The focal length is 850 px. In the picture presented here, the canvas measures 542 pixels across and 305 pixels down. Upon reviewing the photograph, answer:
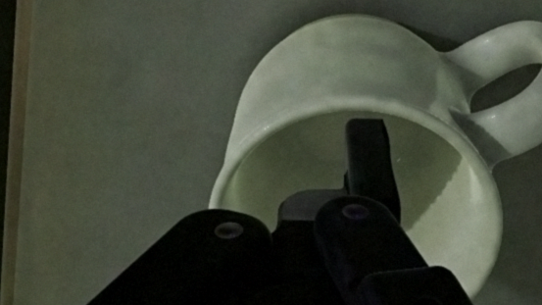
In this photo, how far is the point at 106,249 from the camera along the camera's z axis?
38.2 centimetres

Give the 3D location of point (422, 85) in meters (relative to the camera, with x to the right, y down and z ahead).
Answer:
(0.046, -0.020, 0.255)

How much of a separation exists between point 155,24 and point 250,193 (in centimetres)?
7.9

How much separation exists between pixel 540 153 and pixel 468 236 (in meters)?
0.09

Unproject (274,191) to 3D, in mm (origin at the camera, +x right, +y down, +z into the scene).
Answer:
(2, 15, 323)

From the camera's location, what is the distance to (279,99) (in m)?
0.25

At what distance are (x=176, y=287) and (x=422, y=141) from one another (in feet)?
0.77

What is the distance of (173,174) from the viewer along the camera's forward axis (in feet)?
1.18

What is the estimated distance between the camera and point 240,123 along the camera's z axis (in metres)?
0.27

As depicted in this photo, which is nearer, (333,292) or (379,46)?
(333,292)

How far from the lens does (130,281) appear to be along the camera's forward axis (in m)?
0.11

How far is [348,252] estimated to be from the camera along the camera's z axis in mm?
114

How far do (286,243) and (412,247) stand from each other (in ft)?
0.07

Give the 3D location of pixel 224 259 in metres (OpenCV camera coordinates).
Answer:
(-0.006, 0.014, 0.113)

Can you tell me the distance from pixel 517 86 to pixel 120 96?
15.9cm

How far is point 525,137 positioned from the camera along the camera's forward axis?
9.60 inches

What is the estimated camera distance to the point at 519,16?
1.038 ft

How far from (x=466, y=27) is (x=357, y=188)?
19.9 cm

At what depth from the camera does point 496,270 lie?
1.219 feet
